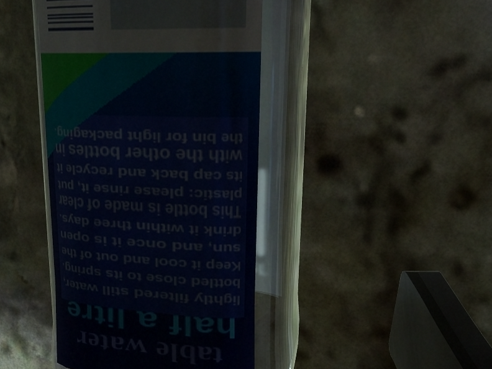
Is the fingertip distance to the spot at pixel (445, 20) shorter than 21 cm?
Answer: yep
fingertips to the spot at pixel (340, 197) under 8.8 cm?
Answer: yep
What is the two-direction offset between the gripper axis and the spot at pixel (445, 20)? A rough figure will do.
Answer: To line the gripper up with the spot at pixel (445, 20) in its own frame, it should move 7 cm to the right and 5 cm up.
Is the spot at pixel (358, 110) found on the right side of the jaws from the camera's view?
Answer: yep
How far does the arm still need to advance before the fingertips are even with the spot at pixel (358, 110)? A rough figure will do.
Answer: The approach depth from the fingertips to the spot at pixel (358, 110) is about 4 cm.
